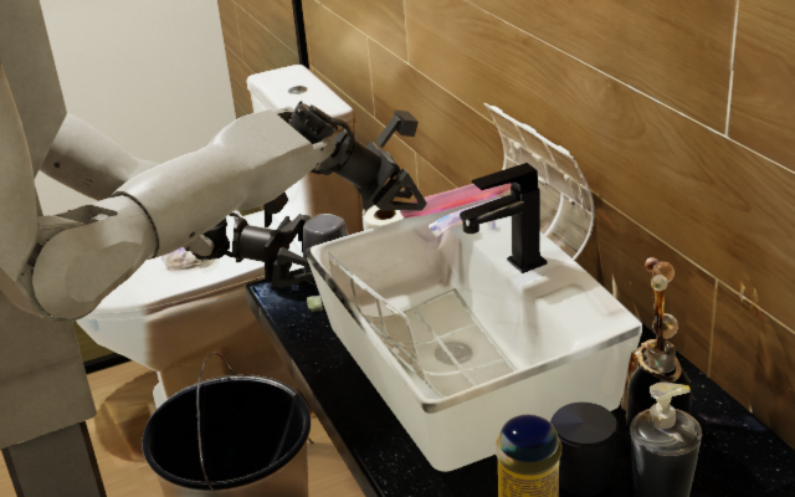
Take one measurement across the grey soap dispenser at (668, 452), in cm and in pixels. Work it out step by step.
Actual span ≈ 7.4 cm
Opposite edges: (631, 452), (697, 452)
Apparent span = 697 - 631 = 66 px
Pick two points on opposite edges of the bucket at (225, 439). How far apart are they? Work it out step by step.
Actual span ≈ 33.9 cm
Opposite edges: (145, 424), (310, 424)
Apparent span = 310 - 145 = 165 px
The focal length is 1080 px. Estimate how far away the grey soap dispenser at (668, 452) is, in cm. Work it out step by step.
Distance from the camera = focal length × actual span / apparent span = 1080 × 7.4 / 66 = 121.1 cm
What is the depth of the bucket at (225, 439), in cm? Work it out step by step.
Distance from the camera = focal length × actual span / apparent span = 1080 × 33.9 / 165 = 221.9 cm
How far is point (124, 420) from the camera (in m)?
2.78
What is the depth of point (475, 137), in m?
2.00
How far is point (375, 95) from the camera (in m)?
2.43
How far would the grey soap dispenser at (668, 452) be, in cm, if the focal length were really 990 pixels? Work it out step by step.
Distance from the camera = focal length × actual span / apparent span = 990 × 7.4 / 66 = 111.0 cm
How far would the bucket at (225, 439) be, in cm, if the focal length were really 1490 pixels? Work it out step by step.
Distance from the camera = focal length × actual span / apparent span = 1490 × 33.9 / 165 = 306.1 cm
